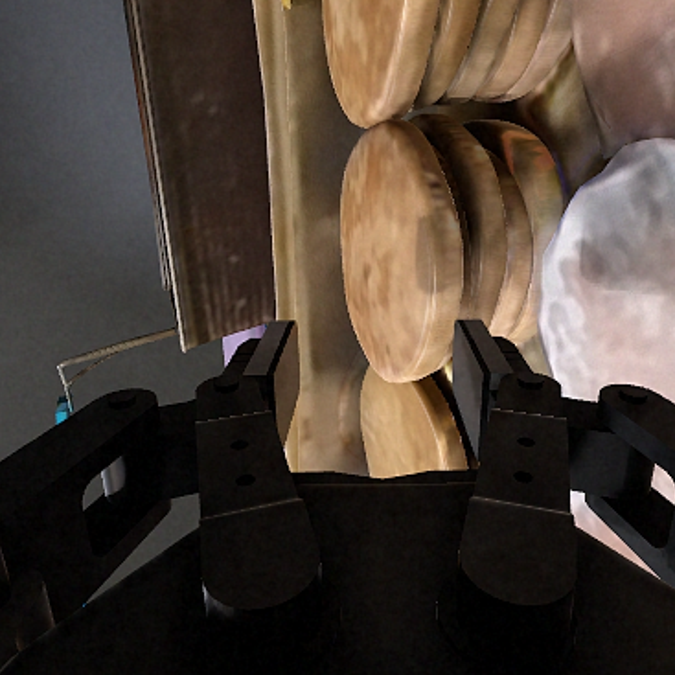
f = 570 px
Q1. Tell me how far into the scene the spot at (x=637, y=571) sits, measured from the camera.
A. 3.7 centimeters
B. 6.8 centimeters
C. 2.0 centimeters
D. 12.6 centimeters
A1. B

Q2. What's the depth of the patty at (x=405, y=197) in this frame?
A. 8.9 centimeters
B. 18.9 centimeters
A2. B

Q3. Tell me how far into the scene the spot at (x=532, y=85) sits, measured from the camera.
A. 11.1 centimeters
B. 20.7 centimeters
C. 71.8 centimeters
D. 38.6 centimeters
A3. B

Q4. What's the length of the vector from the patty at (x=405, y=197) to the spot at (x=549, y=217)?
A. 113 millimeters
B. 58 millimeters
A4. B

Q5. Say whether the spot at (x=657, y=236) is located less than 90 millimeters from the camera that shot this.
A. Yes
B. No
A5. B

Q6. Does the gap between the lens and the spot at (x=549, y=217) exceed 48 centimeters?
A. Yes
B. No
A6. B

